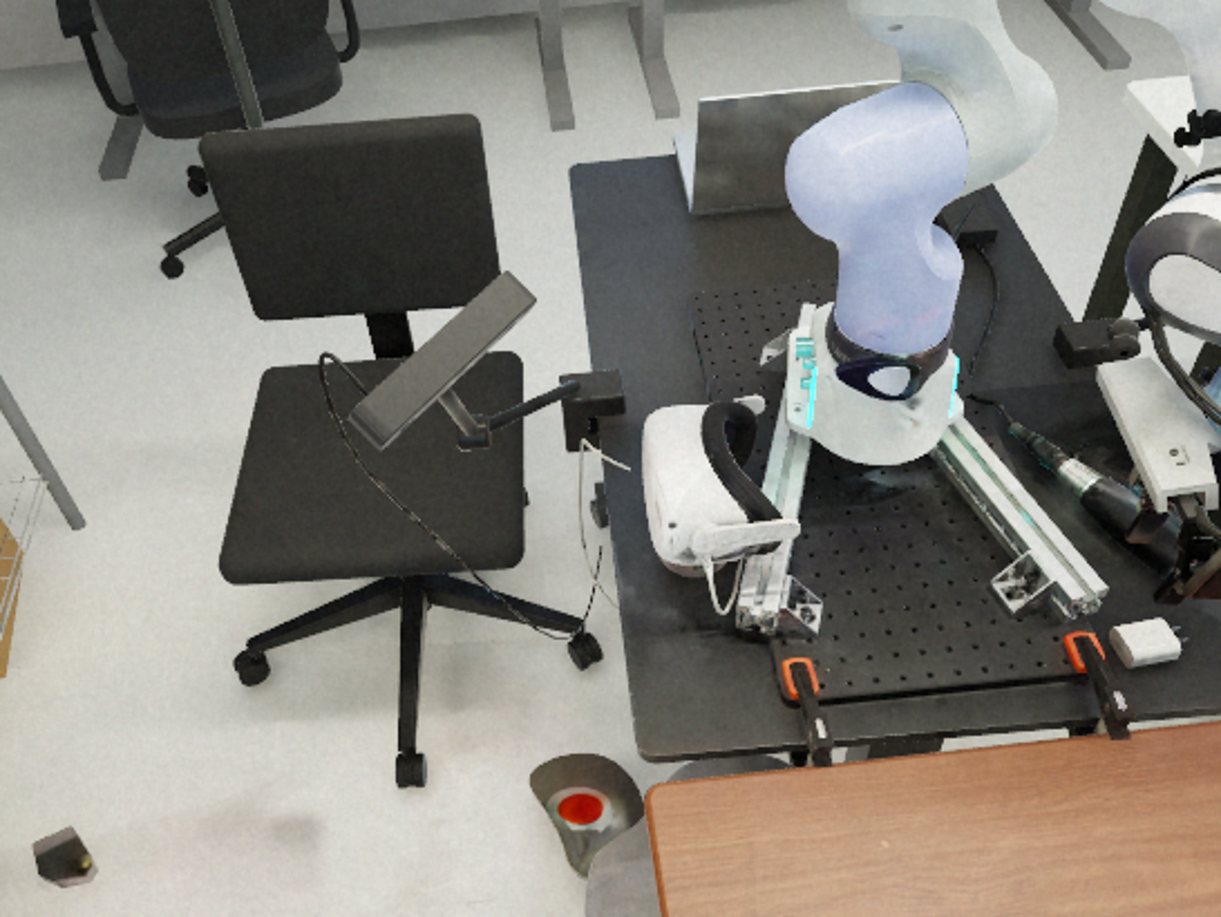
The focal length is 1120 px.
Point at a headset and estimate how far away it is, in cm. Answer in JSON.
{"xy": [687, 526], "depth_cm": 103.0}
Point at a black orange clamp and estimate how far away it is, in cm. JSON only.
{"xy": [801, 667], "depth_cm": 104.3}
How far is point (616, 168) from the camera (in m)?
1.71
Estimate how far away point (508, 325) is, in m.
0.86
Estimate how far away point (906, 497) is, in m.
1.20
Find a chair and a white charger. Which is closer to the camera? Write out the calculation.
Chair: pixel (383, 233), depth ≈ 170.4 cm
White charger: pixel (1155, 634), depth ≈ 104.6 cm
Compare the depths: 104.6 < 170.4
Closer: white charger
